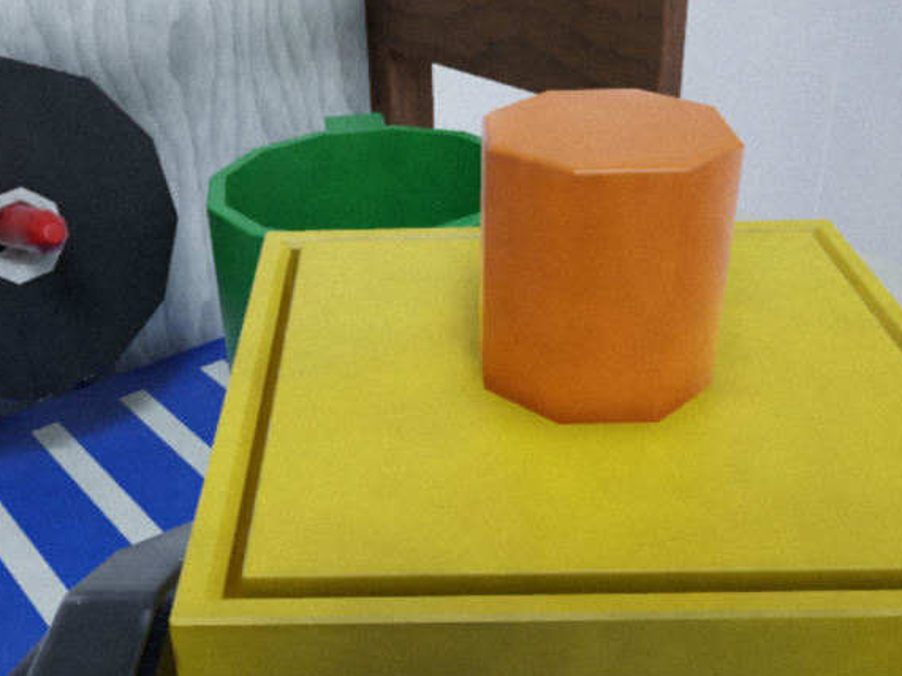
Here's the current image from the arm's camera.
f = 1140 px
Work out how far the gripper fingertips are from the black disc near (90, 300). Answer: Around 5.3 inches.
